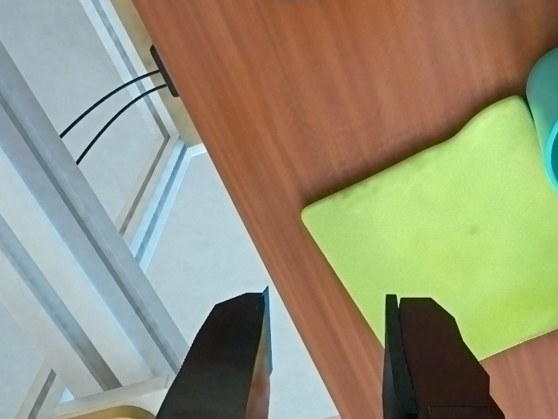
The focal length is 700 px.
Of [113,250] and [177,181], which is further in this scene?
[177,181]

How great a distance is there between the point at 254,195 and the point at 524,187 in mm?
105

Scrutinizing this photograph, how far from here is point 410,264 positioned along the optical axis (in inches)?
11.22

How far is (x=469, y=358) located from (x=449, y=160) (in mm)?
137

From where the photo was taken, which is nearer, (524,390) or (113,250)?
(113,250)

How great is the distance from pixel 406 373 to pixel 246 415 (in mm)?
31

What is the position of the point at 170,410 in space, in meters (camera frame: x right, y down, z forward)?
(-0.019, 0.035, 0.123)

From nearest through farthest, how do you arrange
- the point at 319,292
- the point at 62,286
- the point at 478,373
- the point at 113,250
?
the point at 478,373 < the point at 62,286 < the point at 113,250 < the point at 319,292

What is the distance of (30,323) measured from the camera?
0.27m

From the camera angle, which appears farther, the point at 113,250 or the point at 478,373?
the point at 113,250

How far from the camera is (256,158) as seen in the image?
272 mm

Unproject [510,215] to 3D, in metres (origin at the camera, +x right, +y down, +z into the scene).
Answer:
(0.091, 0.002, 0.269)

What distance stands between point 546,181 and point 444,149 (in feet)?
0.14

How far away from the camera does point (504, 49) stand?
0.24 m

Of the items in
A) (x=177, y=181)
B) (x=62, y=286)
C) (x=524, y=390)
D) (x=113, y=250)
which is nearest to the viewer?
(x=62, y=286)

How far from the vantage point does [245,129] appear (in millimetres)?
266

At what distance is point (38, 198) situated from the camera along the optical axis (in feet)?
0.81

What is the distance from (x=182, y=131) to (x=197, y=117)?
68.6cm

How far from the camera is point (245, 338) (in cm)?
13.8

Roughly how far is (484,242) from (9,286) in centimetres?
18.3

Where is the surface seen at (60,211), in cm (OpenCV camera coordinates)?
(-7.8, 0.1, 25.6)

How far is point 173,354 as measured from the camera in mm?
308

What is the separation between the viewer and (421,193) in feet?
0.88
